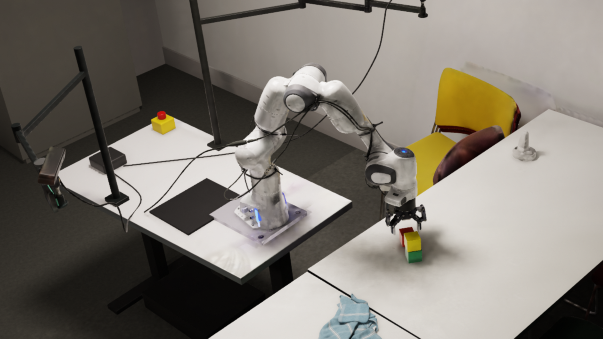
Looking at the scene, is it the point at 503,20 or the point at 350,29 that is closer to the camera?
the point at 503,20

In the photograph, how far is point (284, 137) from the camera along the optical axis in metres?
3.171

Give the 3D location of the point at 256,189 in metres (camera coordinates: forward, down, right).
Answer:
(3.189, 0.076, -0.169)

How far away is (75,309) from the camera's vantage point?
13.598 feet

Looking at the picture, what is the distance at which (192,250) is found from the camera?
3207 millimetres

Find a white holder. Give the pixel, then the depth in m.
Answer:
[524,151], 3.545 m

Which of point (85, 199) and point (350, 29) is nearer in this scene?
point (85, 199)

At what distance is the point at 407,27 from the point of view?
14.553ft

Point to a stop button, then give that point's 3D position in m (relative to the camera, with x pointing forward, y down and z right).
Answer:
(159,123), at (3.958, -0.214, -0.656)

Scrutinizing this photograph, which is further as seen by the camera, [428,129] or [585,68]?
[428,129]

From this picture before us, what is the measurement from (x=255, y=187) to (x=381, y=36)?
78.6cm

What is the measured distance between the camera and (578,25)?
3.673m

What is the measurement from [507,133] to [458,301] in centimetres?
122.0

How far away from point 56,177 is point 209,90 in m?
1.442

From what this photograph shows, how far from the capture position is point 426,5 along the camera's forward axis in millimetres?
4276

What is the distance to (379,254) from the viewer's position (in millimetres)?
3106

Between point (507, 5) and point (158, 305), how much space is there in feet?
6.932

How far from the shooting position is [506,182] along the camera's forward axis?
3.419 m

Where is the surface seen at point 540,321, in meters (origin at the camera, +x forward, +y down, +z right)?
(3.782, 0.670, 1.054)
